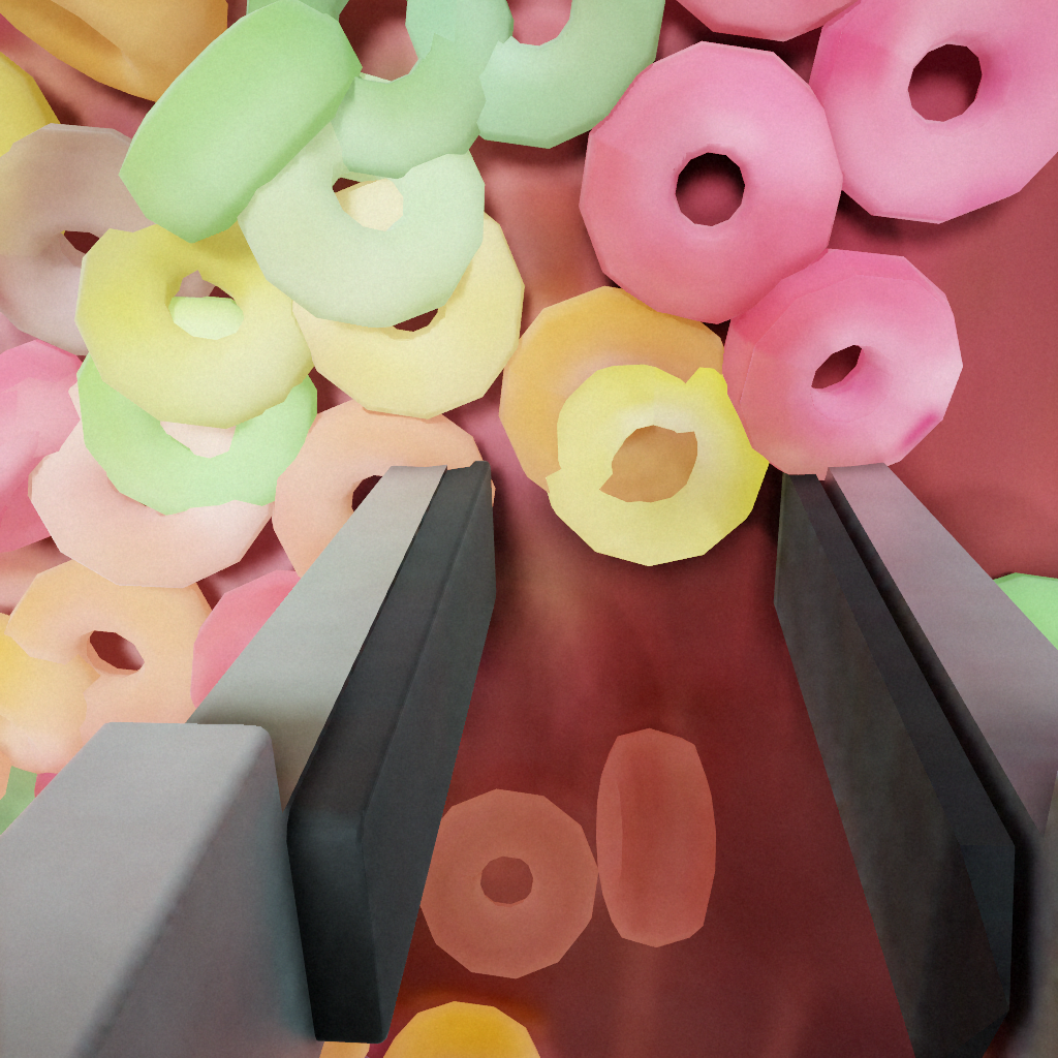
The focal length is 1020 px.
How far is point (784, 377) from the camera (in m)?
0.07
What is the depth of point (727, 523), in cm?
7.8
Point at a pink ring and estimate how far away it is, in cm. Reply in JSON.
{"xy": [667, 93], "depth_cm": 6.6}
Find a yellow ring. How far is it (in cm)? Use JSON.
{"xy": [645, 534], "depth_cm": 7.8}
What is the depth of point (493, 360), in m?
0.07
